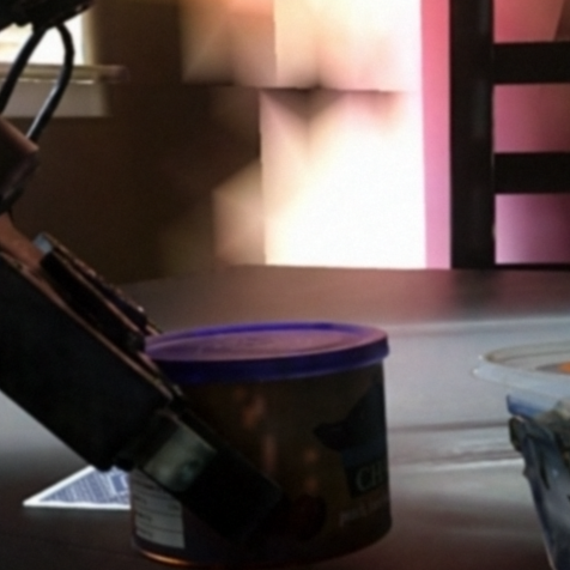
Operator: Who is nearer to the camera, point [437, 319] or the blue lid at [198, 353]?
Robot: The closer one is the blue lid at [198, 353].
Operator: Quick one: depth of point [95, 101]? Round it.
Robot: Somewhere near 79 inches.
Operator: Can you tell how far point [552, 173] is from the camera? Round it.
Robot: 57 inches or so.
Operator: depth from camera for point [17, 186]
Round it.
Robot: That's 15 inches.
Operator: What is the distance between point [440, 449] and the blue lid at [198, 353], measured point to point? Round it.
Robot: ~8 inches
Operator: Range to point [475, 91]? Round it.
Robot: Approximately 58 inches.
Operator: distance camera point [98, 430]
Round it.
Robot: Close to 13 inches.
